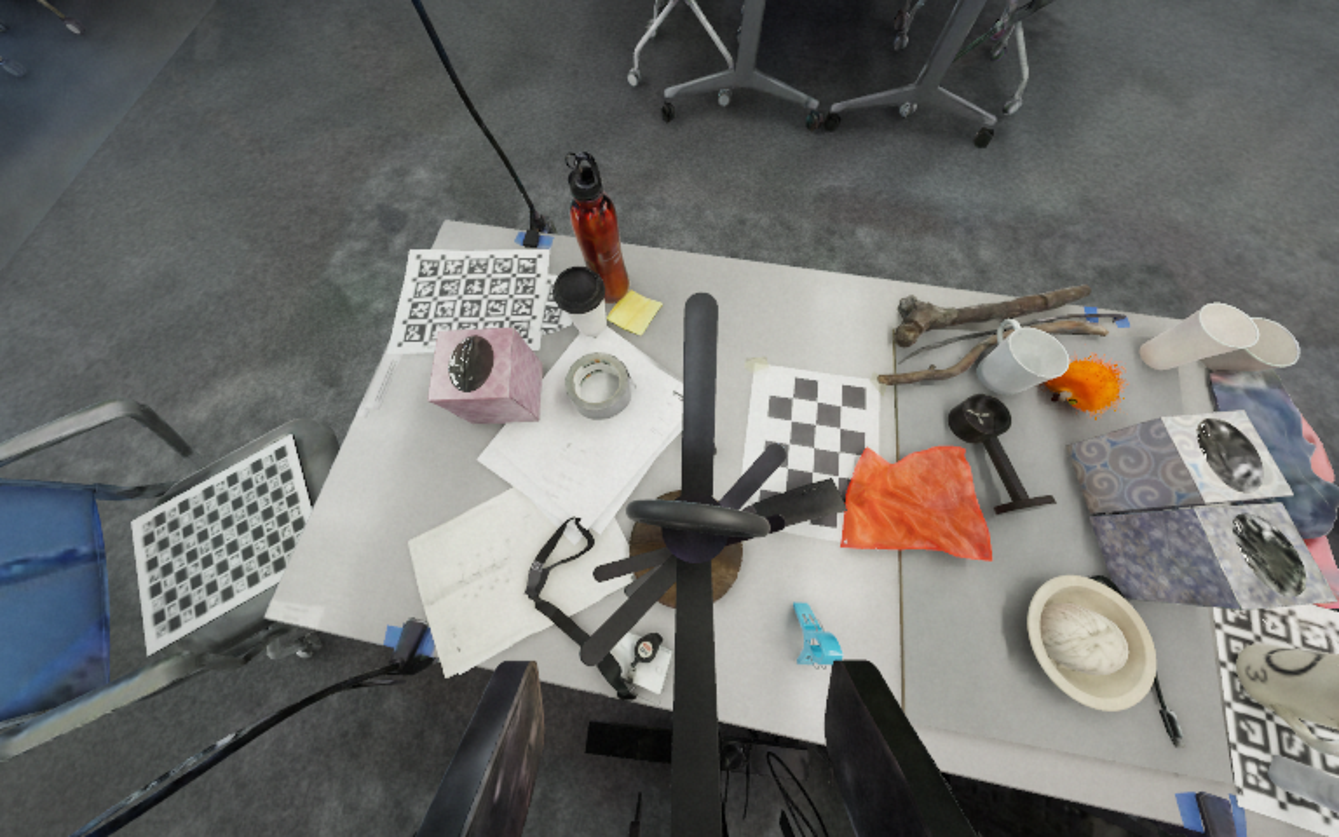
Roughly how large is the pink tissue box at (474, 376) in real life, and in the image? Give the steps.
Physical size ≈ 16.5 cm
Opposite edges: (431, 376), (542, 376)
Size in pixels = 542 - 431 = 111 px
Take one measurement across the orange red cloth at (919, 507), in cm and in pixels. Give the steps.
Physical size ≈ 15.4 cm
Opposite edges: (916, 548), (925, 449)
Size in pixels = √((925 - 916)² + (548 - 449)²) = 99 px
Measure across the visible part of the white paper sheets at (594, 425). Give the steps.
Physical size ≈ 28.2 cm
Opposite edges: (540, 486), (653, 360)
Size in pixels = √((653 - 540)² + (486 - 360)²) = 169 px
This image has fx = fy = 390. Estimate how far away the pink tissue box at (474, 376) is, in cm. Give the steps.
Distance = focal length × physical size / size in pixels = 390 × 16.5 / 111 = 58.0 cm
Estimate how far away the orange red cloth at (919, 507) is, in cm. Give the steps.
Distance = focal length × physical size / size in pixels = 390 × 15.4 / 99 = 60.7 cm
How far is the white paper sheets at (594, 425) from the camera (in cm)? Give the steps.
Distance = focal length × physical size / size in pixels = 390 × 28.2 / 169 = 65.1 cm
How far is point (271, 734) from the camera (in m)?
1.16
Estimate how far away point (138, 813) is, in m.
0.32
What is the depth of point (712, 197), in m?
1.76
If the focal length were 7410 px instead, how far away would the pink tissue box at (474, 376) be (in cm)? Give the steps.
Distance = focal length × physical size / size in pixels = 7410 × 16.5 / 111 = 1101.5 cm
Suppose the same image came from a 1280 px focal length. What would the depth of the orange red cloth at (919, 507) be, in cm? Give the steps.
Distance = focal length × physical size / size in pixels = 1280 × 15.4 / 99 = 199.1 cm
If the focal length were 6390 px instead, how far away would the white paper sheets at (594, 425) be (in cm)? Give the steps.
Distance = focal length × physical size / size in pixels = 6390 × 28.2 / 169 = 1066.3 cm
